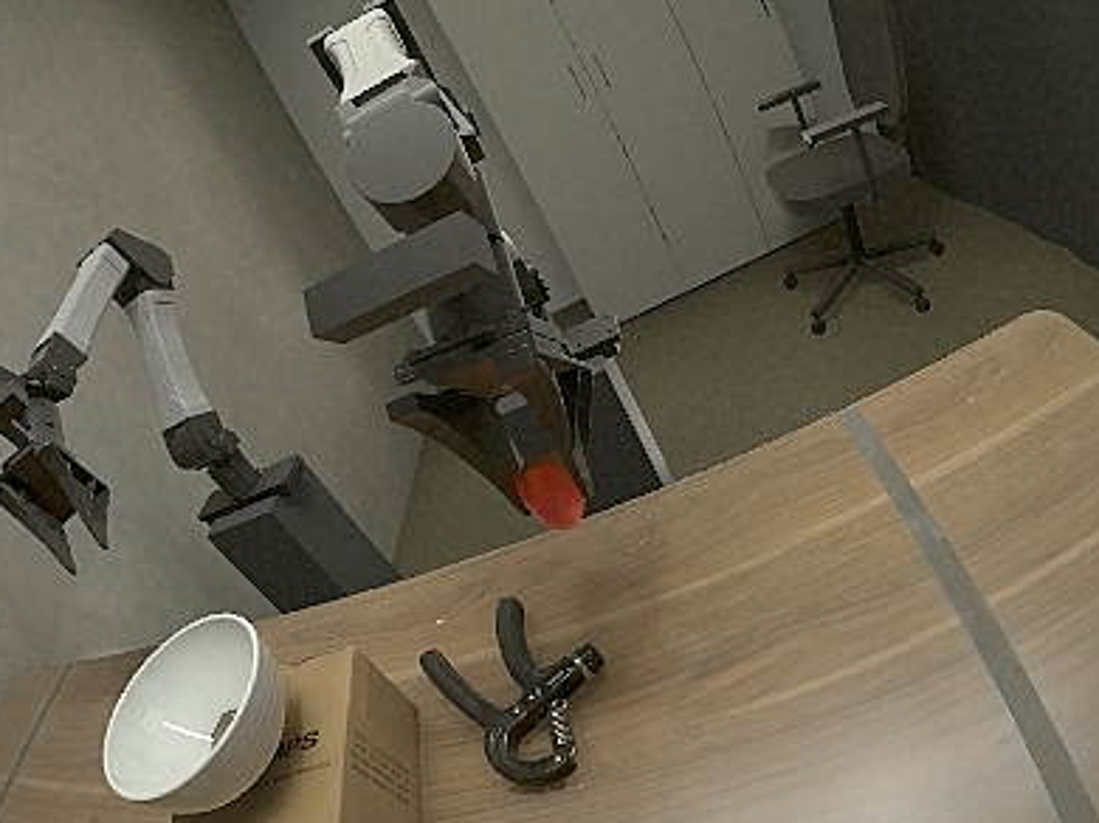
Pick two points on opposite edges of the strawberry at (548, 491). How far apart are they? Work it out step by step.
True span ≈ 4.9 cm
Endpoints: (529, 459), (571, 529)
Span in pixels = √((571 - 529)² + (529 - 459)²) = 82 px
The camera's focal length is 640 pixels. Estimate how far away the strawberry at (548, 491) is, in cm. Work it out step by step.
Depth = focal length × true span / span in pixels = 640 × 4.9 / 82 = 38.2 cm
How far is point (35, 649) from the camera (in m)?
0.803
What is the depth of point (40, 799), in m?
0.450
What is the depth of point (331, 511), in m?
0.957
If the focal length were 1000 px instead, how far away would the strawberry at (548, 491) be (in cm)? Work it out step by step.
Depth = focal length × true span / span in pixels = 1000 × 4.9 / 82 = 59.8 cm
